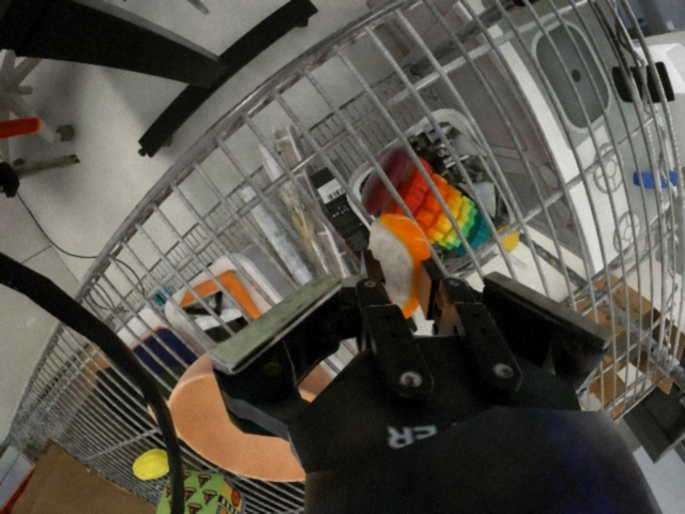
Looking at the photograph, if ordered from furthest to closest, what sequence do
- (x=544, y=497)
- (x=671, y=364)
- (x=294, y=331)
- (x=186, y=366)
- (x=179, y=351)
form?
(x=179, y=351) → (x=671, y=364) → (x=186, y=366) → (x=294, y=331) → (x=544, y=497)

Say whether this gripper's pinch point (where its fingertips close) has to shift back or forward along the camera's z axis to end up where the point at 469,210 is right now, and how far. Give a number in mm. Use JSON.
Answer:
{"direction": "forward", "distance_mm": 386}

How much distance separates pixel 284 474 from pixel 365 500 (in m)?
0.207

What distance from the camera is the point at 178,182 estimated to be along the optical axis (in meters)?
0.182

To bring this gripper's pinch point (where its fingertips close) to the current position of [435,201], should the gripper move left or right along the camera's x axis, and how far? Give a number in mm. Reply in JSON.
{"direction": "right", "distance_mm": 134}

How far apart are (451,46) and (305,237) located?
20.38 inches

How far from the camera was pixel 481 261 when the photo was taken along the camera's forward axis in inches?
26.83

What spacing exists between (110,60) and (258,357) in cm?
50.0

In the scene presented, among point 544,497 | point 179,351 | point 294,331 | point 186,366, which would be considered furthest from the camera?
point 179,351

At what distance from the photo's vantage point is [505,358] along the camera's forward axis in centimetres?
7.5

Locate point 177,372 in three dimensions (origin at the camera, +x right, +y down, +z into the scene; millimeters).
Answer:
(-410, 285, 666)

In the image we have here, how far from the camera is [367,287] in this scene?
122mm

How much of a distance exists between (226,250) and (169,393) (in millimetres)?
759

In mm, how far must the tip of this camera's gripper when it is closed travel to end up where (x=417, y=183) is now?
386

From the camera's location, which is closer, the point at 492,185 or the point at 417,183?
the point at 417,183

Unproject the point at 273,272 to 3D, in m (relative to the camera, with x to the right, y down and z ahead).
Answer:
(-0.174, 0.039, 0.778)

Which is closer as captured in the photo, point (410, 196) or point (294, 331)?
point (294, 331)

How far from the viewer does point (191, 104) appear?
0.699 meters

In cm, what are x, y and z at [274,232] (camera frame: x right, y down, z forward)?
(-16.2, -5.8, 73.5)

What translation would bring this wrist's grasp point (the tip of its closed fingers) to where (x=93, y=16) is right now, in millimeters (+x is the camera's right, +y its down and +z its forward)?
(-322, -289, 34)

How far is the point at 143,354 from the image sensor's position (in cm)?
66.1

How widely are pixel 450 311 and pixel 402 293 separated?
2.02 inches

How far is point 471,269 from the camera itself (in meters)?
0.688

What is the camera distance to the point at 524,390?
7.0cm

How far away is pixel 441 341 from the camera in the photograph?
0.096m

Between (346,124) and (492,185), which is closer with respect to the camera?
(346,124)

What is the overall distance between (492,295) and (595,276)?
0.199 meters
